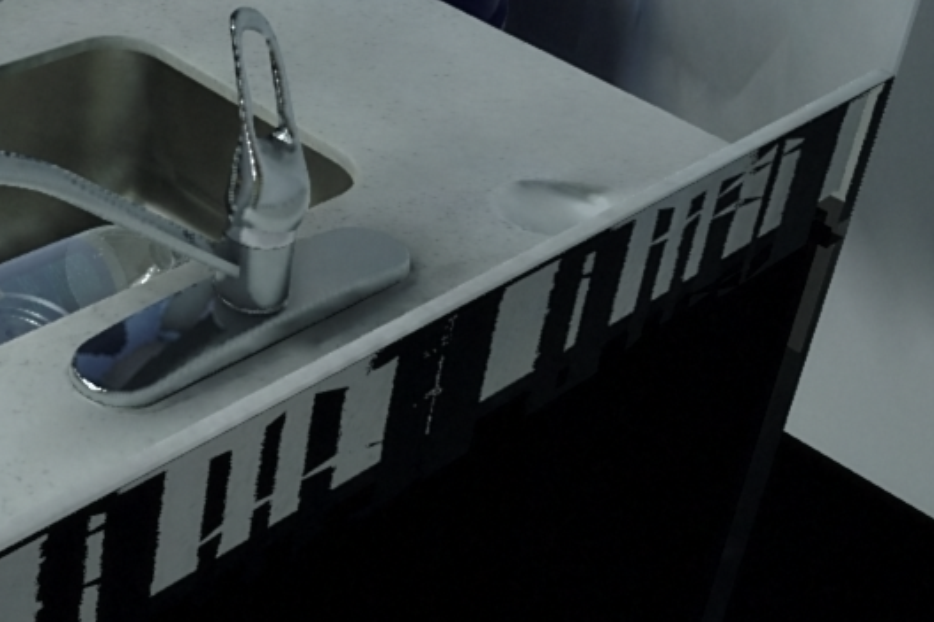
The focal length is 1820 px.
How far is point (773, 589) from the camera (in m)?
2.188
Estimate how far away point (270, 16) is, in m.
1.432
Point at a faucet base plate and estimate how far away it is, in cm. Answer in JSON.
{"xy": [126, 369], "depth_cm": 99.6}
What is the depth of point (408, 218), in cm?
118.6
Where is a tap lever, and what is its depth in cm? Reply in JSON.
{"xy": [264, 197], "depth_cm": 101.1}
